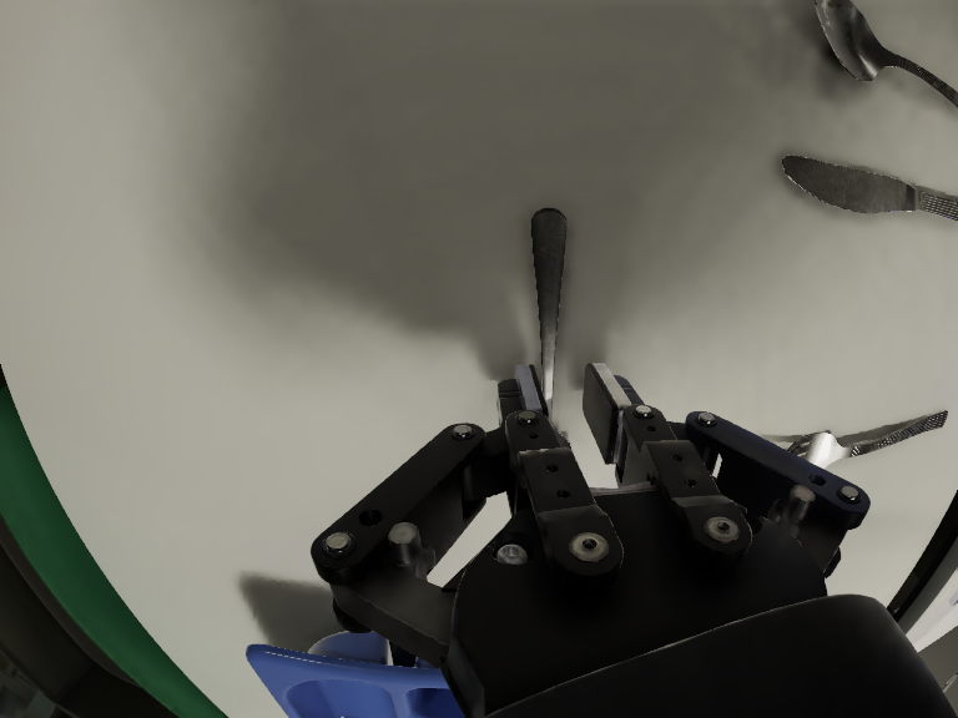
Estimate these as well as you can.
How far the fingers are from the silver spoon at (850,31)?
(A) 12.8 cm
(B) 21.7 cm
B
Distance of the point at (117,416) from the lens?
(A) 34.5 cm
(B) 64.4 cm
(C) 120.4 cm
(D) 18.5 cm
D
gripper pushed 1.9 cm where it points... still short of the point at (92,51)?
(A) Yes
(B) No
B
How far does the point at (28,227) lie from the point of view of this shot?
(A) 6.5 cm
(B) 14.3 cm
B
